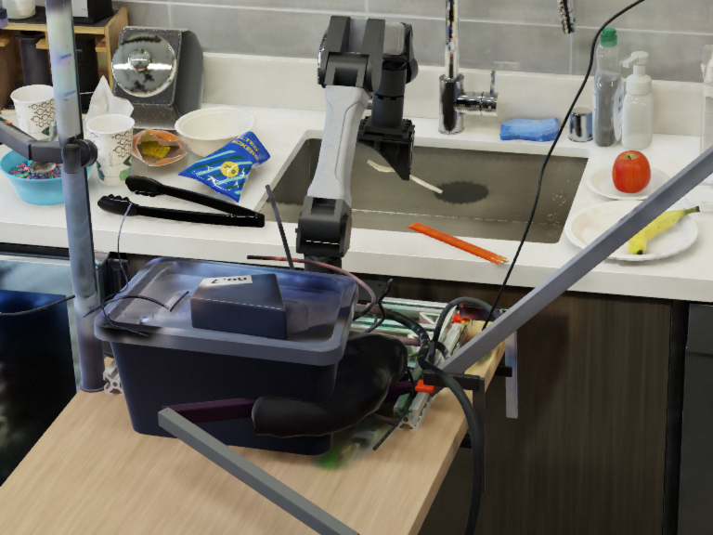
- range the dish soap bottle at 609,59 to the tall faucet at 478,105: 0.9 feet
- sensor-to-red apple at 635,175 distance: 12.5 feet
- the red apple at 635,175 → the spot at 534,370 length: 1.3 feet
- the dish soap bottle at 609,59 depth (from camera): 13.0 feet
